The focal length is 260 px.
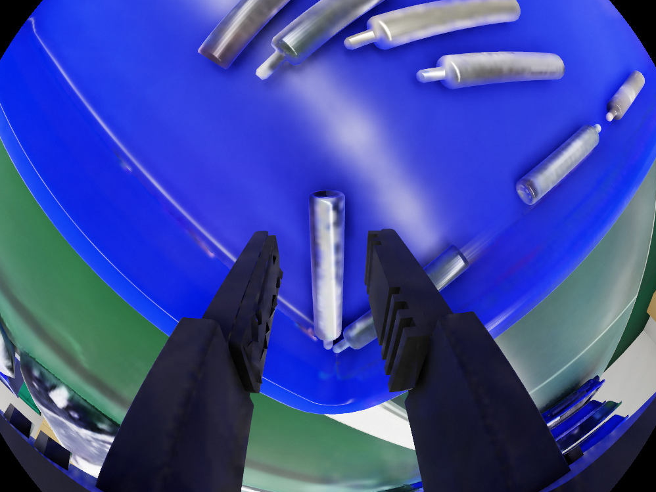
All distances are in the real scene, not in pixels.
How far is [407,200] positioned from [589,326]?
0.272 metres

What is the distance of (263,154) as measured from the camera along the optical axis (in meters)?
0.073

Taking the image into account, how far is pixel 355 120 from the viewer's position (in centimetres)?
7.0

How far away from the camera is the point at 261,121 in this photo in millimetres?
68

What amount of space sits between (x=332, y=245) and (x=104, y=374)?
250 mm

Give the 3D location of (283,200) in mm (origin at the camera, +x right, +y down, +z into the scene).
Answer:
(-14, -14, 80)

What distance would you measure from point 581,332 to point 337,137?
29.3 cm

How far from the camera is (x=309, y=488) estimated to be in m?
0.363

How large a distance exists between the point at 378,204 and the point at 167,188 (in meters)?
0.071

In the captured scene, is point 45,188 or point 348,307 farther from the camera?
point 348,307

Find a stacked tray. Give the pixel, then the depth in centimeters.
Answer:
(556,427), 23.6 centimeters

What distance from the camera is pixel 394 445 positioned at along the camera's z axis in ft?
0.722

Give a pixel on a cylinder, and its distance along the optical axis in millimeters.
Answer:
(326, 247), 76 millimeters

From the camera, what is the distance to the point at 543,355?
0.545 feet

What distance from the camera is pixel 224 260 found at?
0.281 ft

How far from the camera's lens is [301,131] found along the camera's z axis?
0.231 ft

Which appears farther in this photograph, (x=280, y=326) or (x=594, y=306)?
(x=594, y=306)

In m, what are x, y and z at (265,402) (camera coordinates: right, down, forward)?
(-0.044, 0.111, 0.156)
